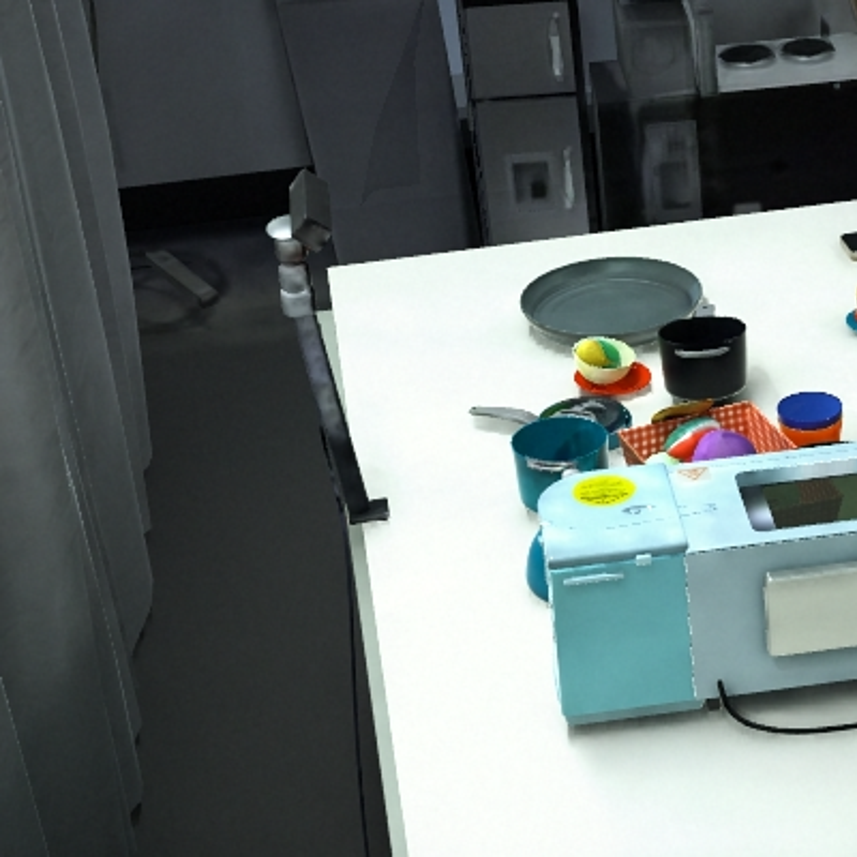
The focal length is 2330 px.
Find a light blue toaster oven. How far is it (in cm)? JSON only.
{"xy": [633, 540], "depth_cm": 227.1}
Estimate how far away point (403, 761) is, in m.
2.33
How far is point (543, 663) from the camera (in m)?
2.47
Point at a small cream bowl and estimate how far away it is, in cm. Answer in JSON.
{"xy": [626, 350], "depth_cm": 304.3}
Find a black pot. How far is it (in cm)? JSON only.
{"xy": [714, 356], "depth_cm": 291.6}
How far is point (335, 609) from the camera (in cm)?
398.1
